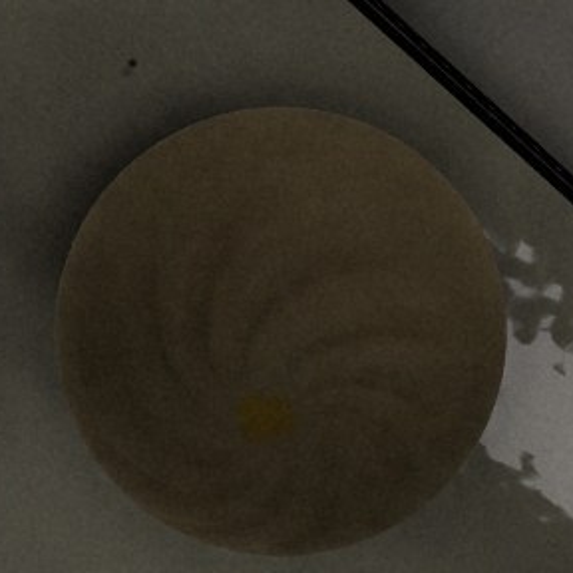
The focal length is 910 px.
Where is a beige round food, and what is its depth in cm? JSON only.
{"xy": [351, 375], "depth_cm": 10.2}
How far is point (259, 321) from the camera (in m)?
0.100
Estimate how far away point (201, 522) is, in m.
0.113
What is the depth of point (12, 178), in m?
0.136
